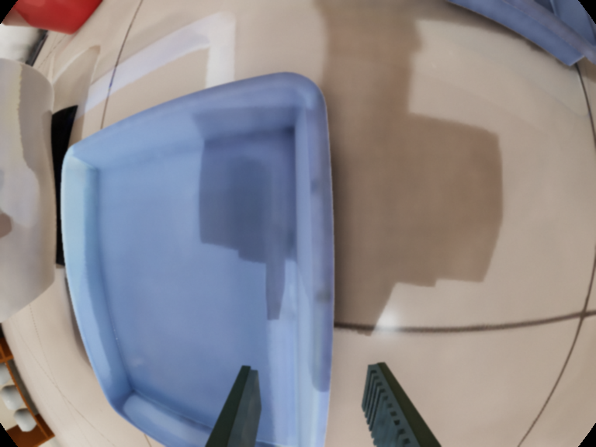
> How long would a straight line from the spot at pixel (459,437) to the spot at pixel (173,79) be, in millimeters?
341 mm.
> What's the distance between the spot at pixel (344,96) and the spot at pixel (37,245), in millimeters?
281 mm.
> Along the viewing direction, how far away is the spot at pixel (491,94), in millimeters?
95 mm.
> In this picture, how far from the camera is the spot at pixel (50,157), in millimeters?
162 mm.
> Taking the spot at pixel (344,96) as the closer one, how much farther is the spot at pixel (173,79), in millimeters?
28 mm.
> The spot at pixel (459,437) or the spot at pixel (37,245): which one is nearer the camera?
The spot at pixel (459,437).
